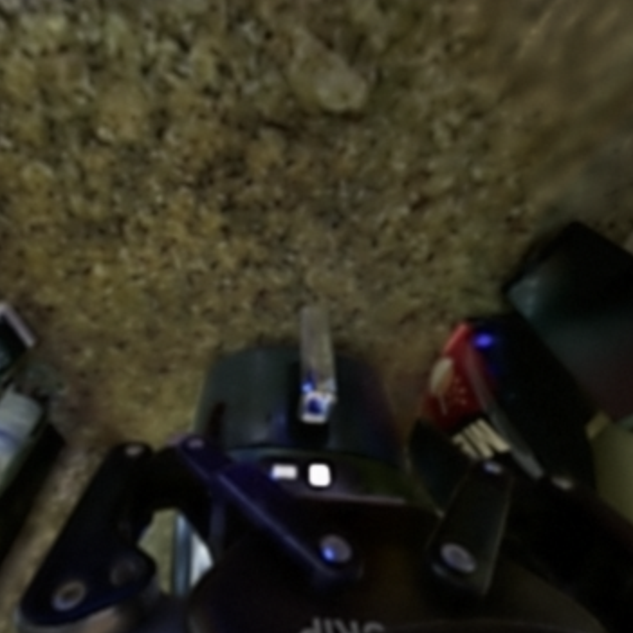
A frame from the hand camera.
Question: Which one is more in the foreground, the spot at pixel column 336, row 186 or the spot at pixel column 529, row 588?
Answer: the spot at pixel column 529, row 588

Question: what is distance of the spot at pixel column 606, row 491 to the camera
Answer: about 43.2 centimeters

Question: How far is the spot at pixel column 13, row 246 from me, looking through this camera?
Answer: about 34.3 centimeters

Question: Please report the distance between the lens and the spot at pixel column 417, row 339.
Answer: about 47.9 centimeters

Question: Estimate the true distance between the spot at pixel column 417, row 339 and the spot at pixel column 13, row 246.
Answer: about 50.6 centimeters

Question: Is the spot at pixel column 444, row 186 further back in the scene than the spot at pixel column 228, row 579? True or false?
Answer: true

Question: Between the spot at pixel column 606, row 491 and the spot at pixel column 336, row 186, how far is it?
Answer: about 46.2 centimeters

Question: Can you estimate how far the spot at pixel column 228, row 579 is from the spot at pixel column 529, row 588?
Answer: about 6.4 centimeters

